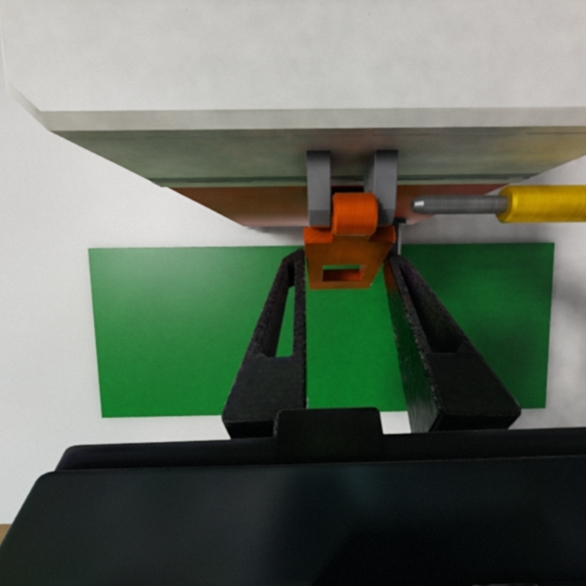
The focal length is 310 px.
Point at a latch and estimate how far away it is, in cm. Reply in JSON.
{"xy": [359, 210], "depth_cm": 8.5}
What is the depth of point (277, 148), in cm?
8.6
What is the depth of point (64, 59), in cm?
6.8
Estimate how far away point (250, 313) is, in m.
0.271
